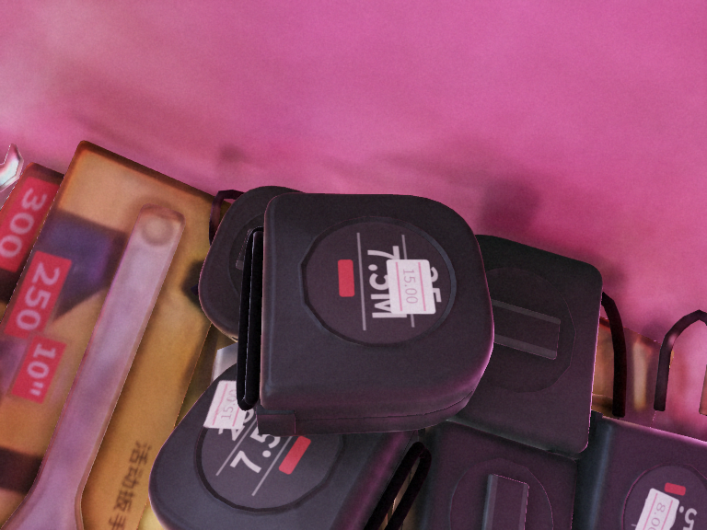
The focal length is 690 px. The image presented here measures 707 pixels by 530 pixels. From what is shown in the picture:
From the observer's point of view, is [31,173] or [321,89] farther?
[31,173]

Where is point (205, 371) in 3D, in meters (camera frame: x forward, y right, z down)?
(0.313, -0.067, 0.048)

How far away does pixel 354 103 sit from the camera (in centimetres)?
23.6

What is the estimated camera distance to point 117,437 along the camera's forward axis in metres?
0.30

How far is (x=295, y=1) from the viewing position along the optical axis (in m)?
0.20

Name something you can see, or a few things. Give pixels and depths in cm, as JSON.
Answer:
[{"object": "spanner", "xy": [16, 157], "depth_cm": 32.6}]

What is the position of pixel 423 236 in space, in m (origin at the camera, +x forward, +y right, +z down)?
(0.251, 0.025, -0.010)

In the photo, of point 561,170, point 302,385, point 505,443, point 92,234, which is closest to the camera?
point 302,385

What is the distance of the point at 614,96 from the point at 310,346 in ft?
0.39

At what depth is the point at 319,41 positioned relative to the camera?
8.23 inches

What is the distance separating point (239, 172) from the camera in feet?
1.01

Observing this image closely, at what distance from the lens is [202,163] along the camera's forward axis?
307 millimetres

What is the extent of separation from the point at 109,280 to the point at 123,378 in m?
0.04

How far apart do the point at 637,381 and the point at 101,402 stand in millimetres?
251

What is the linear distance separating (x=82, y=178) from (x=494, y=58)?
0.639 feet

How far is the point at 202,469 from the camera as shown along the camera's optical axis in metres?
0.25

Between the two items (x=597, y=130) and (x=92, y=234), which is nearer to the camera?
(x=597, y=130)

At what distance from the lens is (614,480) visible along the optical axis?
28.2 centimetres
